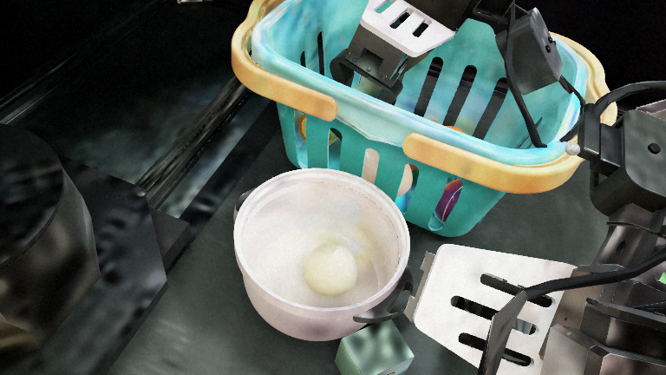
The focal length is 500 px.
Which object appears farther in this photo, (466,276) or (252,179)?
(252,179)

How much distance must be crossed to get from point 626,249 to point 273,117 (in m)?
0.35

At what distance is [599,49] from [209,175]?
0.42m

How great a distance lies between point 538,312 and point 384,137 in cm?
15.0

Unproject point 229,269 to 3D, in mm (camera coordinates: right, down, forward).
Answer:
(-79, 62, 378)

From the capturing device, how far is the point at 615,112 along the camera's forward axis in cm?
34.8

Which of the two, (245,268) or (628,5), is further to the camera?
(628,5)

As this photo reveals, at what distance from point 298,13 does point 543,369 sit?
32.7 centimetres

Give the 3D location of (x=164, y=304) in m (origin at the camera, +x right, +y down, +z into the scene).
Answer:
(-0.120, 0.083, 0.353)

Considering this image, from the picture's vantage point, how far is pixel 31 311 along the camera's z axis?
0.27 metres

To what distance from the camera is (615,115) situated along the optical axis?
34.6cm

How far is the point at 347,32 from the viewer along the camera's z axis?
47.9cm

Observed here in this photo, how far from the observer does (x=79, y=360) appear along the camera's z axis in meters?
0.29

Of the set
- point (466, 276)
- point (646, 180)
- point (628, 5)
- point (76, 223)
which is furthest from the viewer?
point (628, 5)

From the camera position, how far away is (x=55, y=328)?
0.975ft

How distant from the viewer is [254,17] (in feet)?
1.30

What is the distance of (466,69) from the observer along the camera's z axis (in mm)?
565
